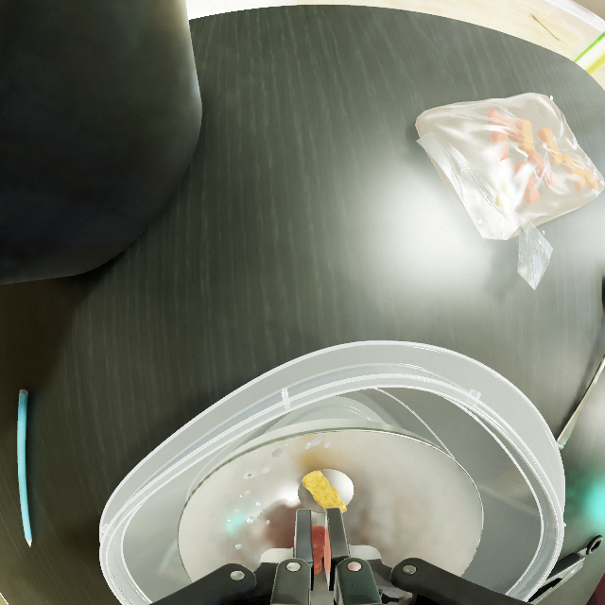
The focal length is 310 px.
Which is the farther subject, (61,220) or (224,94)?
(224,94)

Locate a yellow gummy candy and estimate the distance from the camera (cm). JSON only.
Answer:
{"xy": [331, 498], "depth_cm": 13.9}

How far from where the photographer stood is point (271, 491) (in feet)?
0.467

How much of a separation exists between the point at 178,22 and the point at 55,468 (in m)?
0.266

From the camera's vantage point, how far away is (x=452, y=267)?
155 millimetres

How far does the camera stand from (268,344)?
0.154 metres

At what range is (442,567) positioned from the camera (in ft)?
0.330

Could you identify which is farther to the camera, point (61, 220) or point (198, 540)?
point (198, 540)

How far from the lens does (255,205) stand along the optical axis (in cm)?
15.6

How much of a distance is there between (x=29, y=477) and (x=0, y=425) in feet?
0.155

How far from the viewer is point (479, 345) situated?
0.505 feet

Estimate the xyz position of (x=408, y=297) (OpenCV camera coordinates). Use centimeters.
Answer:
(5.4, -0.3, 15.5)

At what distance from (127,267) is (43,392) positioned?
0.109m

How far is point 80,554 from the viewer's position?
149mm

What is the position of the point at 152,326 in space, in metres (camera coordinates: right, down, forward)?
(-0.080, 0.013, 0.155)

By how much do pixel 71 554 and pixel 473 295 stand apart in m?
0.356

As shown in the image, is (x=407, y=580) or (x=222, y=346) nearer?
(x=407, y=580)

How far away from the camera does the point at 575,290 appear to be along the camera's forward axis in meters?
0.155

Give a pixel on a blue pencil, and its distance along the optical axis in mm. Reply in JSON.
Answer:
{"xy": [21, 458], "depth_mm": 146}
